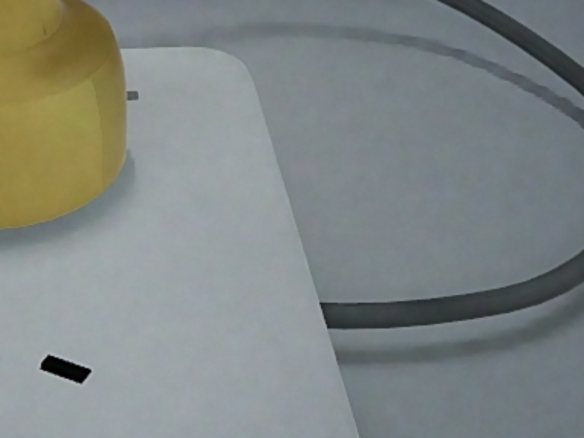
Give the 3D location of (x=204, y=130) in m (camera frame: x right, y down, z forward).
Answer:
(-0.015, -0.015, 0.251)

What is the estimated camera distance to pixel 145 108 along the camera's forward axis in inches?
10.06

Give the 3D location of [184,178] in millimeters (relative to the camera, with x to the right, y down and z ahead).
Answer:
(-17, -6, 238)

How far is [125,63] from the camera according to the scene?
268 millimetres

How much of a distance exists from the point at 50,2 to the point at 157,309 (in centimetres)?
4.8

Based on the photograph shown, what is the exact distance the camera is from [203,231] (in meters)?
0.227

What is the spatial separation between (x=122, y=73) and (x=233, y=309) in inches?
1.66

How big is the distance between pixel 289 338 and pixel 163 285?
0.021 m

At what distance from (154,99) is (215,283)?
0.175ft

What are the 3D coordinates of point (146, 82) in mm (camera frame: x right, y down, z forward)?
(-26, -24, 263)

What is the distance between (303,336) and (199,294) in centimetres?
1.7

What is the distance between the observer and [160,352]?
0.203 m

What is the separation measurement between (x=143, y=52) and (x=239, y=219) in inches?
2.18

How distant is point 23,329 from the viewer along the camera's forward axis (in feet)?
0.671

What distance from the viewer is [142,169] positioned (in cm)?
24.0

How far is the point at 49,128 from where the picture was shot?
21.2 cm

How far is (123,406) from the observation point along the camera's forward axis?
193 millimetres

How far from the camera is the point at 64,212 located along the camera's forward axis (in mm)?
221
